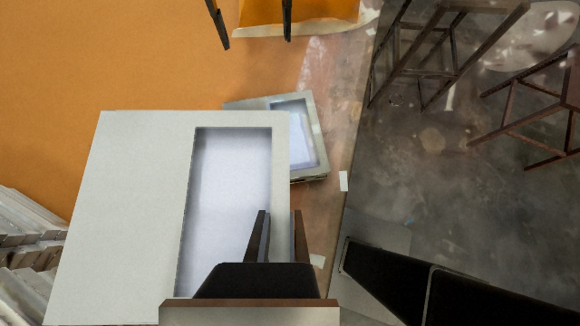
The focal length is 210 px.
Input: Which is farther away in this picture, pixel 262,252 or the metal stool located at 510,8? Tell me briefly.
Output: Farther: the metal stool located at 510,8
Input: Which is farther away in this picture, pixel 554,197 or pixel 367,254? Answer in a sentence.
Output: Pixel 554,197 is farther.
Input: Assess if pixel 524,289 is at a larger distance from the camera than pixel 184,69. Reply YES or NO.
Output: YES.
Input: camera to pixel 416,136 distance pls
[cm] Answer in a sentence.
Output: Pixel 416,136 sits about 137.0 cm away.
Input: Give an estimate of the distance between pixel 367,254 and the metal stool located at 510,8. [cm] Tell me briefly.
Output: About 108.7 cm.
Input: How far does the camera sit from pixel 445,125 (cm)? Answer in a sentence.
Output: Its depth is about 139.1 cm.
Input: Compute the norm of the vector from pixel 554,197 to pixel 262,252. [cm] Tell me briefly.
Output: Just about 196.5 cm.
